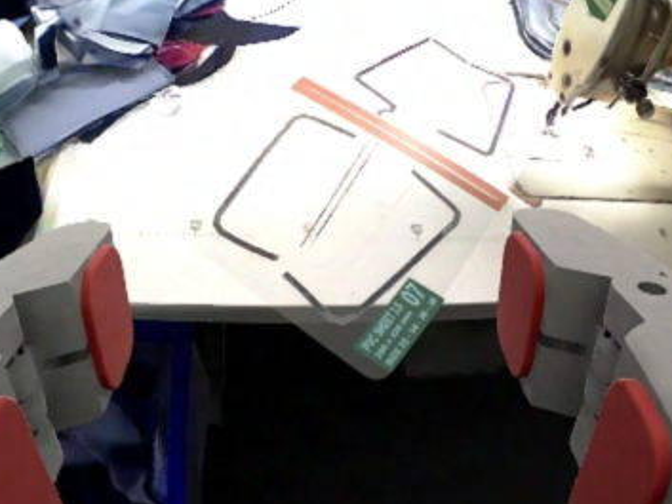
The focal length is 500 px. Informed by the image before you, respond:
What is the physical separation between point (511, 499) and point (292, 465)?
0.513 metres

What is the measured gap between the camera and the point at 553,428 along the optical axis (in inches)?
43.51

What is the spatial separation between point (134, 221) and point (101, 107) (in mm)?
153

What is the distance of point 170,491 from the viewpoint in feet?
1.453

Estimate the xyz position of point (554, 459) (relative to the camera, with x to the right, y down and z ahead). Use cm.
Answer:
(53.7, 50.8, 106.6)

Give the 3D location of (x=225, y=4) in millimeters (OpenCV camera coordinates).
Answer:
(-147, -335, 603)

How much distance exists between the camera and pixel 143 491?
21.74 inches

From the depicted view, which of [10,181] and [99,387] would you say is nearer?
[99,387]

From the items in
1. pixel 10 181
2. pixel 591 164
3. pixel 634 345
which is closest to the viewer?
pixel 634 345

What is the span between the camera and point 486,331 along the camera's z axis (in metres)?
1.166

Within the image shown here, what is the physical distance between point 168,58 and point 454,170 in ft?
1.108

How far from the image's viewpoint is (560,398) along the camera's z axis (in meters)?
0.099

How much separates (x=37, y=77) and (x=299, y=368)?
33.34 inches

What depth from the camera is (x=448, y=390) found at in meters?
1.134

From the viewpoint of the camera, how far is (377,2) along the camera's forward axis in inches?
25.19

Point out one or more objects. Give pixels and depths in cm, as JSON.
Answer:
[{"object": "clear sewing template", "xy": [351, 200], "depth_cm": 45.6}]

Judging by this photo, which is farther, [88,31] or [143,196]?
[88,31]

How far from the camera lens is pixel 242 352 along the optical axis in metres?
1.125
